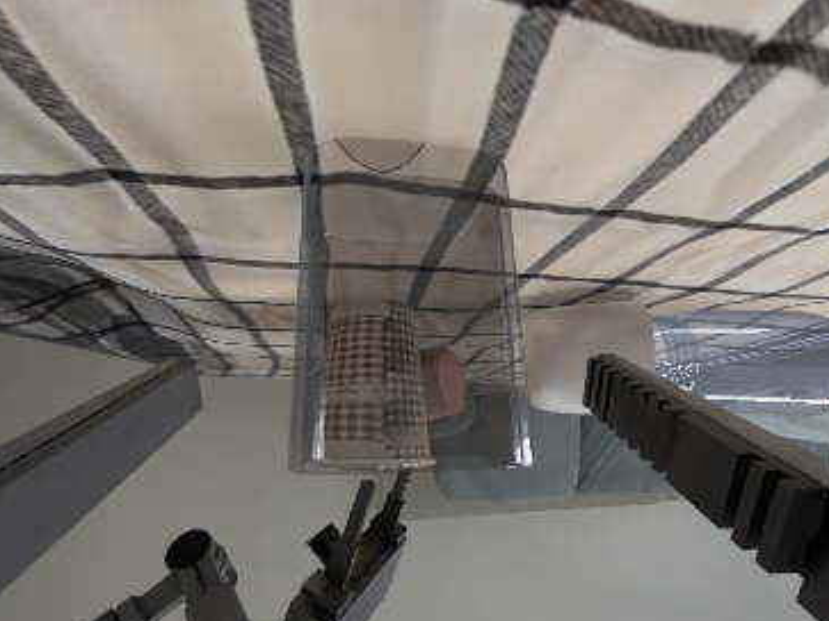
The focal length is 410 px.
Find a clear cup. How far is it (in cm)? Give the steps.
Position in the image: (398, 332)
Endpoints: (409, 141), (409, 472)
Size in pixels = 472 - 141 = 331 px
Real size ≈ 8.2 cm
Depth = focal length * real size / size in pixels = 410 * 8.2 / 331 = 10.2 cm
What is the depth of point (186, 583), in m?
0.540
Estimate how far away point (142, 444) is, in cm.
7.3
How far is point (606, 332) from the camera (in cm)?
21.8
